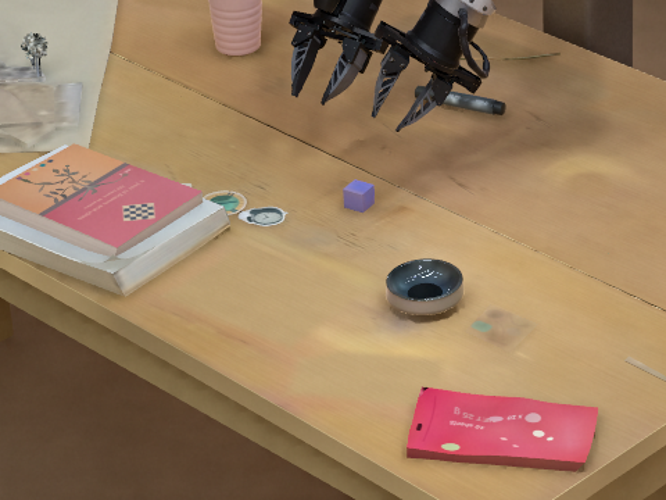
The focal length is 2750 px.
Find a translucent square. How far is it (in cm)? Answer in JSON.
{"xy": [500, 322], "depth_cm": 330.5}
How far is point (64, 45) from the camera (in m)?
3.961
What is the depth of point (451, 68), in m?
3.451
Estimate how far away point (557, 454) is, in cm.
304.9
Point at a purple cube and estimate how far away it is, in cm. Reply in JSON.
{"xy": [361, 203], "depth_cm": 353.2}
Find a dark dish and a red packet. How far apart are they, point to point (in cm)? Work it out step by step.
Dark dish: pixel (430, 282), depth ≈ 336.7 cm
Red packet: pixel (508, 418), depth ≈ 312.0 cm
Gap in the image plane ≈ 17.5 cm
Depth gap = 336.7 − 312.0 = 24.7 cm
Straight-line distance = √(gap in the image plane² + depth gap²) = √(17.5² + 24.7²) = 30.3 cm
